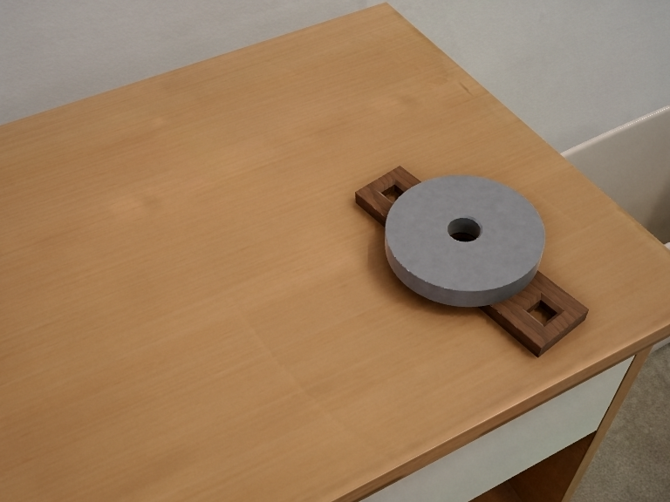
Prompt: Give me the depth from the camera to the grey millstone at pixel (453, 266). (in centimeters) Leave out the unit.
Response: 32.8

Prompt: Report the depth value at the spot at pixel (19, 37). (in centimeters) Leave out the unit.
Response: 47.2

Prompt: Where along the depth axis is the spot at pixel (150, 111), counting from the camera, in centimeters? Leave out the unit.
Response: 46.1

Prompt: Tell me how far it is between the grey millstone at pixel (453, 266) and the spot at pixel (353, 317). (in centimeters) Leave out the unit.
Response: 5.6

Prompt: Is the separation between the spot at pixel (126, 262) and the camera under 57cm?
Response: Yes

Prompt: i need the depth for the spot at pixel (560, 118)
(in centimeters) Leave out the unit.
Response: 82.6

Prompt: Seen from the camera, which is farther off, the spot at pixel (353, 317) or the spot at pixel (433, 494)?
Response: spot at pixel (433, 494)

